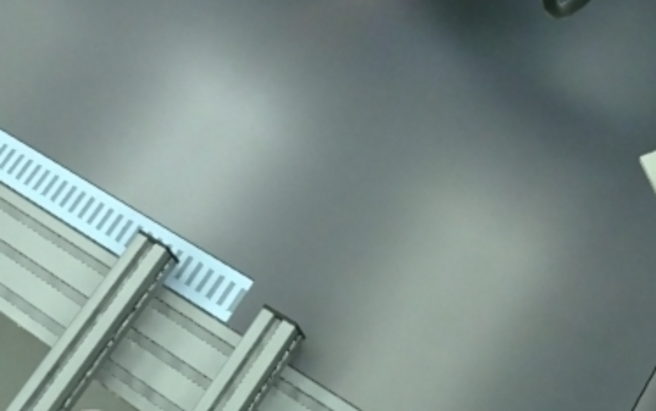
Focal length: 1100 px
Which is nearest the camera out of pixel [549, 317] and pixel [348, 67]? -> Between pixel [549, 317] and pixel [348, 67], the one more in the foreground is pixel [549, 317].
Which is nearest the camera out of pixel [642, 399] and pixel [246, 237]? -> Between pixel [642, 399] and pixel [246, 237], the one more in the foreground is pixel [642, 399].
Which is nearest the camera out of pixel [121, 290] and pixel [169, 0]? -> Between pixel [121, 290] and pixel [169, 0], the one more in the foreground is pixel [121, 290].
